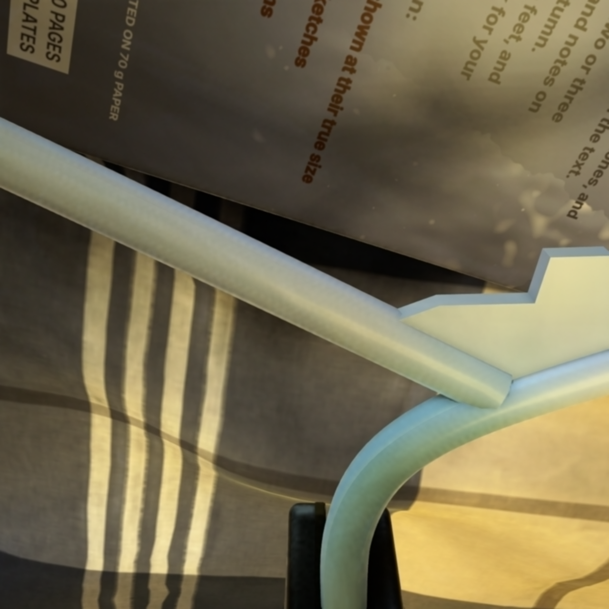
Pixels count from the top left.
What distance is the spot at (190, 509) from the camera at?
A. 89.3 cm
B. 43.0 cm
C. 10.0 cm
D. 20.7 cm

D

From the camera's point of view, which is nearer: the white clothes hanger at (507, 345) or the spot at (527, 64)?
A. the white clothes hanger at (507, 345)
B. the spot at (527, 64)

A

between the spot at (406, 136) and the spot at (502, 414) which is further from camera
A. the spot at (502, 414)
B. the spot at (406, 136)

B

